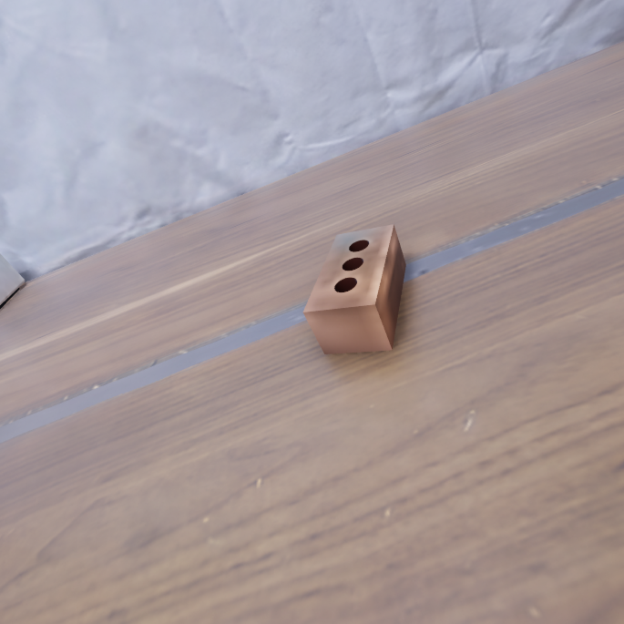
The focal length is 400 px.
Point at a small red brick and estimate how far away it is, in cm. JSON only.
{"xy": [353, 292], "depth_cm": 18.2}
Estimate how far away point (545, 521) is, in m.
0.113
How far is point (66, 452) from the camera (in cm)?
20.5
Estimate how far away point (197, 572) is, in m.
0.134
